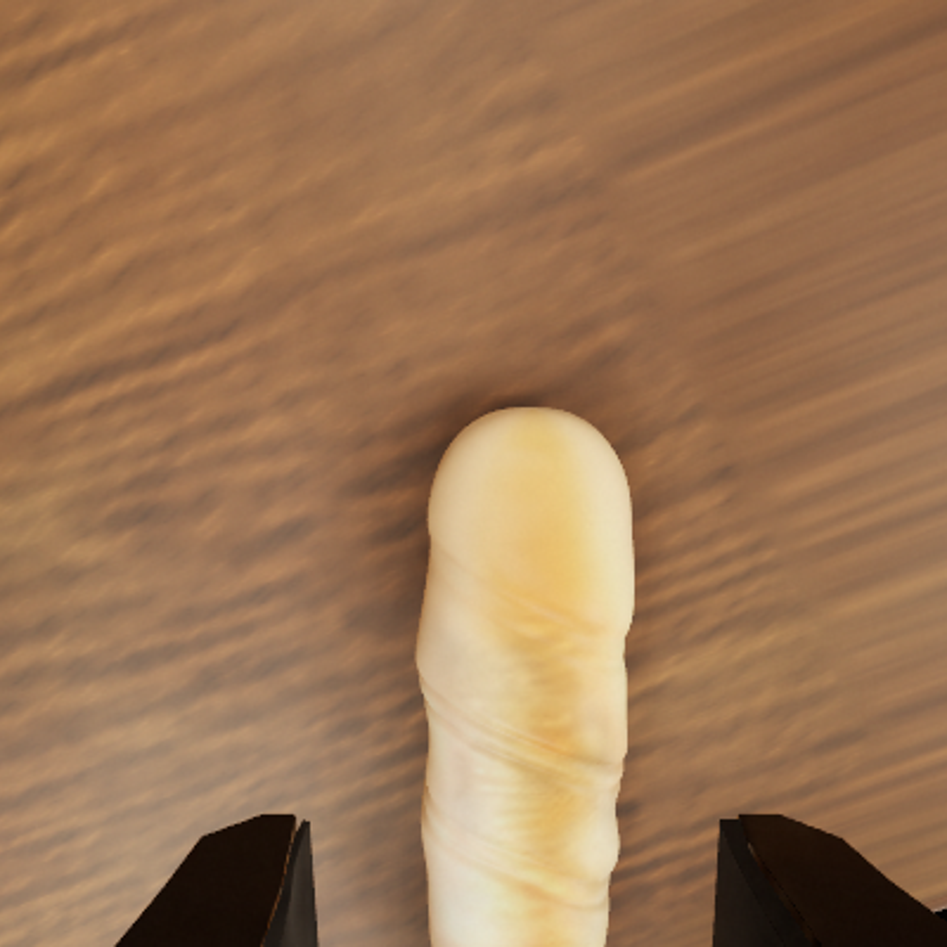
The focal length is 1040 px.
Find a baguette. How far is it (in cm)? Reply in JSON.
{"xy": [524, 877], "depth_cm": 15.9}
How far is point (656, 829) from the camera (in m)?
0.184
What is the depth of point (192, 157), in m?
0.156
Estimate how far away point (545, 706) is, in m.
0.150
